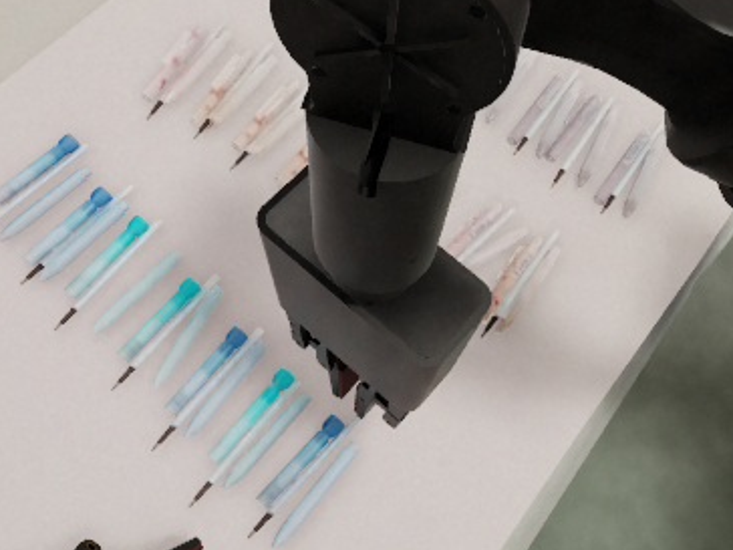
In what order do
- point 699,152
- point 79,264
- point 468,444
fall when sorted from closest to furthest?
1. point 699,152
2. point 468,444
3. point 79,264

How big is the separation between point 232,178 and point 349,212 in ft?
1.35

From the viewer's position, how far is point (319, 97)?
20.1 centimetres

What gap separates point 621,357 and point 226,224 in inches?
12.55

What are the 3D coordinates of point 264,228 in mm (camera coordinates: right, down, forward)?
(-40, -19, 311)

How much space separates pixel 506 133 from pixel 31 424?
0.42m

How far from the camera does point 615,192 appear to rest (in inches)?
24.50

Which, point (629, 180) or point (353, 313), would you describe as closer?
point (353, 313)

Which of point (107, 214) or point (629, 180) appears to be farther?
point (629, 180)

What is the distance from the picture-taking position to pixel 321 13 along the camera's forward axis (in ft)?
0.56

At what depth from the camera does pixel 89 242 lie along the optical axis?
0.58 meters

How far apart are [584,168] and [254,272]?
0.28 meters

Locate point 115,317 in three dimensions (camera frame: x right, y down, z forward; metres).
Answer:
(-0.178, 0.030, 0.563)

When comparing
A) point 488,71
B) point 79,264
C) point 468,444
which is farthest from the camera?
point 79,264

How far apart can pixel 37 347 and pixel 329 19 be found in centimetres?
46.1

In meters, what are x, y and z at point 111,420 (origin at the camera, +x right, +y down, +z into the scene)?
(-0.174, 0.100, 0.543)

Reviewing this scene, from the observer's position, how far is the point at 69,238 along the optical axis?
587mm

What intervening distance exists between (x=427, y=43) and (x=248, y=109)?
49.6 centimetres

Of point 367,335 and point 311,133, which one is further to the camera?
point 367,335

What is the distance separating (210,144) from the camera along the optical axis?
62.9 centimetres

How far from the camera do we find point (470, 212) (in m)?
0.61

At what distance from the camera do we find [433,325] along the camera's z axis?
29.8 cm

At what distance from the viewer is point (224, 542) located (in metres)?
0.52
